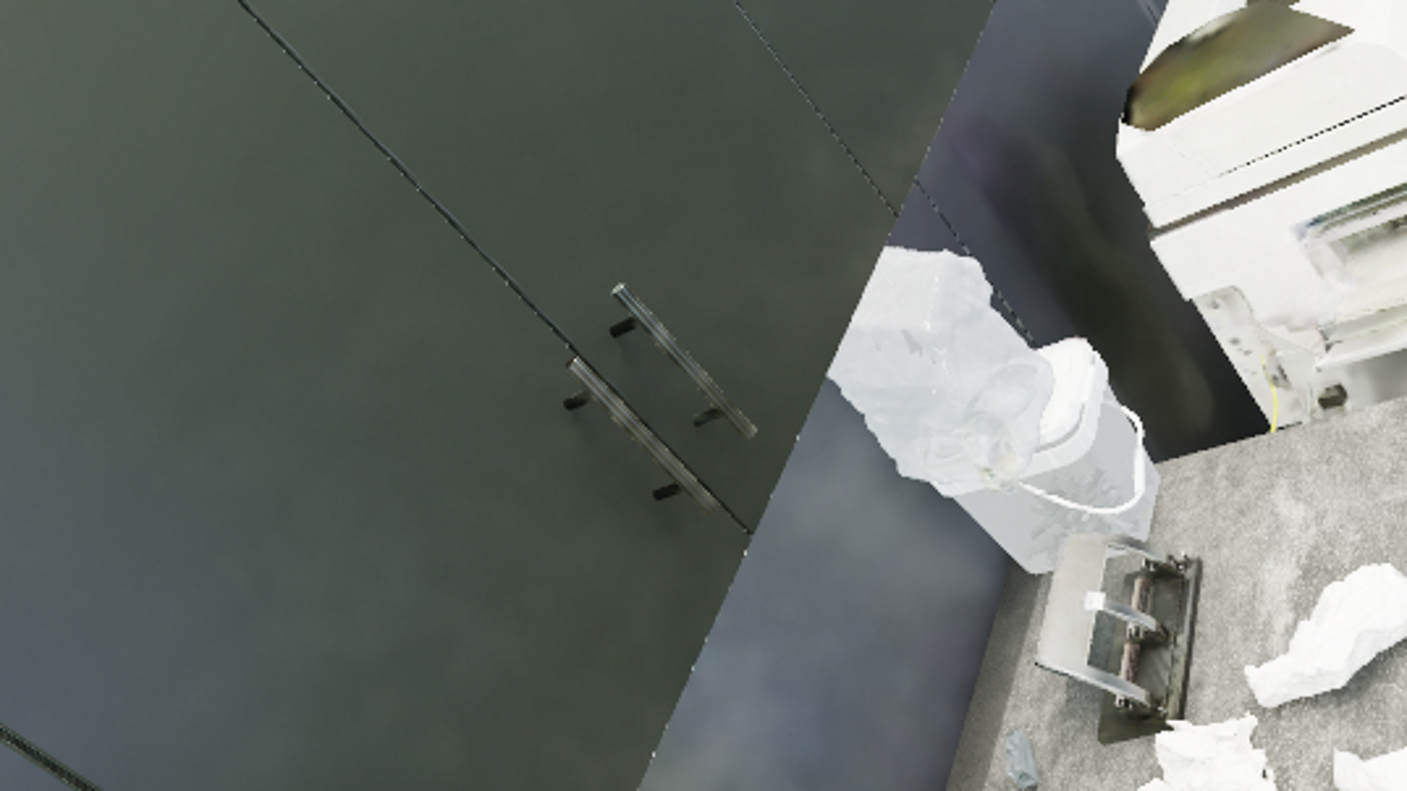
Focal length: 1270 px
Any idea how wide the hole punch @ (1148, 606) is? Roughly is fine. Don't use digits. eighteen centimetres
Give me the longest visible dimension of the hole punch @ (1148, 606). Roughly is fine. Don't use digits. twenty-seven centimetres
